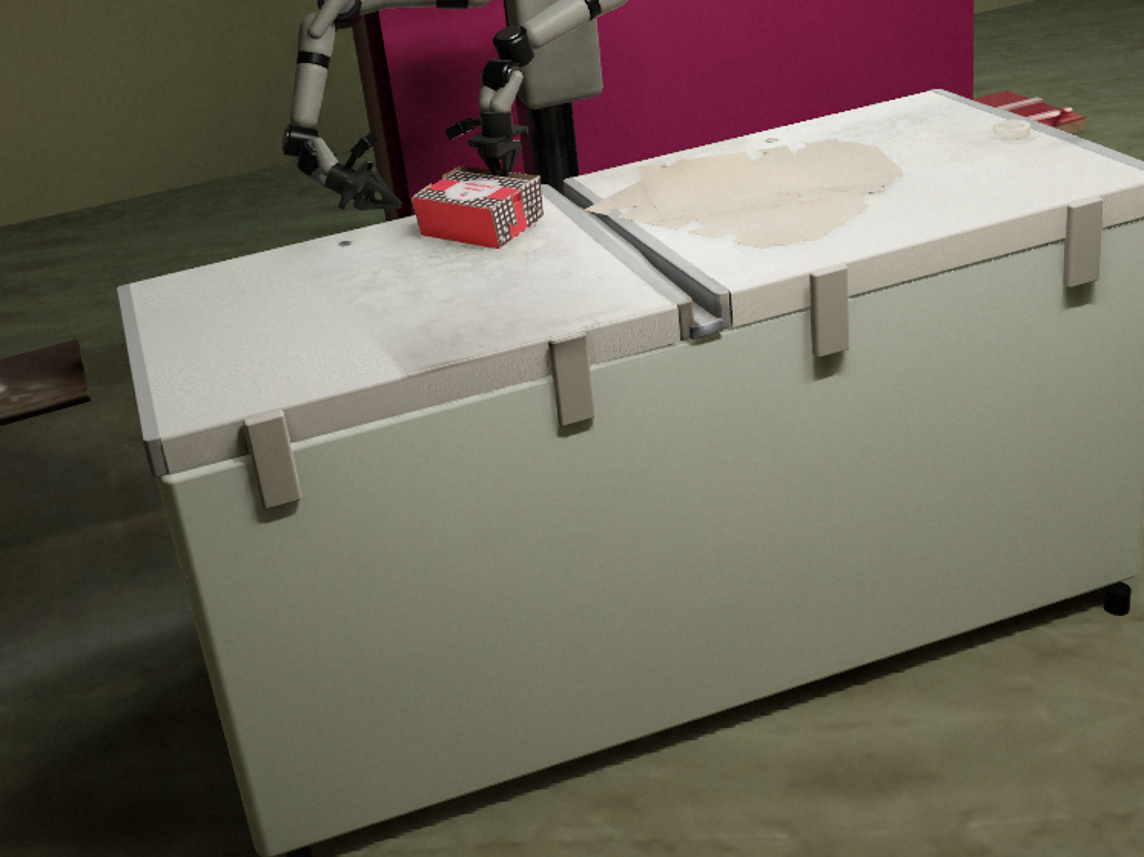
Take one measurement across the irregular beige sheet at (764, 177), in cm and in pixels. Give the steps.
Physical span ≈ 43.8 cm
Opposite edges: (649, 193), (891, 160)
Apparent span = √((891 - 649)² + (193 - 160)²) = 244 px
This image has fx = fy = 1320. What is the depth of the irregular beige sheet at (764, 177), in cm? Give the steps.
Distance from the camera = focal length × physical span / apparent span = 1320 × 43.8 / 244 = 237.0 cm
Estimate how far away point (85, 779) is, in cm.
248.8
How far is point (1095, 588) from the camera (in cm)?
245.3
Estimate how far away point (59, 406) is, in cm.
392.4
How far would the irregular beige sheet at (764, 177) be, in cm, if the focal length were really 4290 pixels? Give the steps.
Distance from the camera = focal length × physical span / apparent span = 4290 × 43.8 / 244 = 770.1 cm
